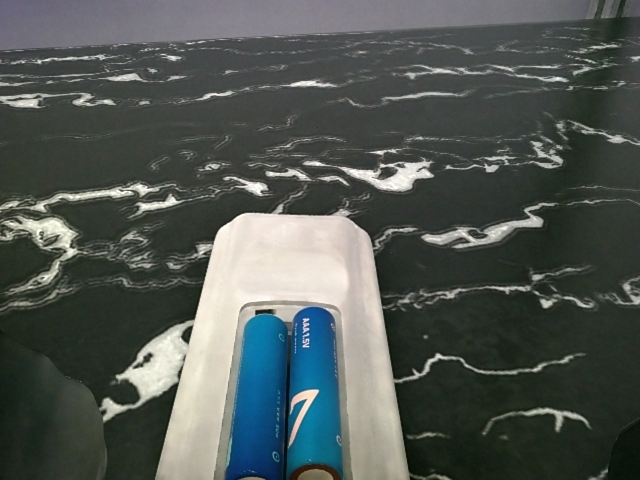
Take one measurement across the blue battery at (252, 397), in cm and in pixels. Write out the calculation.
Real size ≈ 1.0 cm
Endpoints: (235, 396), (285, 399)
Size in pixels = √((285 − 235)² + (399 − 396)²) = 50 px
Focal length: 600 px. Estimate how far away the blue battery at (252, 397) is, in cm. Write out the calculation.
Depth = focal length × real size / size in pixels = 600 × 1.0 / 50 = 12.0 cm
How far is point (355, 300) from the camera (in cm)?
15.3
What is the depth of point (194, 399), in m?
0.126
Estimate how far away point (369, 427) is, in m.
0.119
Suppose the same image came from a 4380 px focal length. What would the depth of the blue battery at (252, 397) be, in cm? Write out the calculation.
Depth = focal length × real size / size in pixels = 4380 × 1.0 / 50 = 87.6 cm
